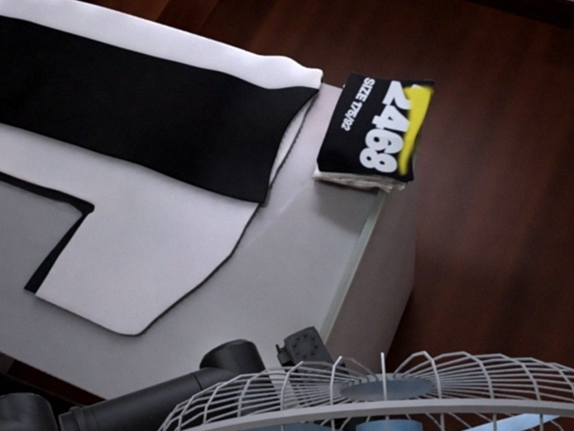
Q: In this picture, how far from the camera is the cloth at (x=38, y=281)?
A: About 1.20m.
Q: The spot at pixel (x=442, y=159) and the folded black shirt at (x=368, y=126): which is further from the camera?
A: The spot at pixel (x=442, y=159).
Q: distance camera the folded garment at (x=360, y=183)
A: About 1.19m.
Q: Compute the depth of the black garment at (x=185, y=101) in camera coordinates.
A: About 1.30m.
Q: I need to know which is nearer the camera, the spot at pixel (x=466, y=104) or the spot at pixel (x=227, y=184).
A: The spot at pixel (x=227, y=184).
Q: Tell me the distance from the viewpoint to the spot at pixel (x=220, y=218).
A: About 1.21m.
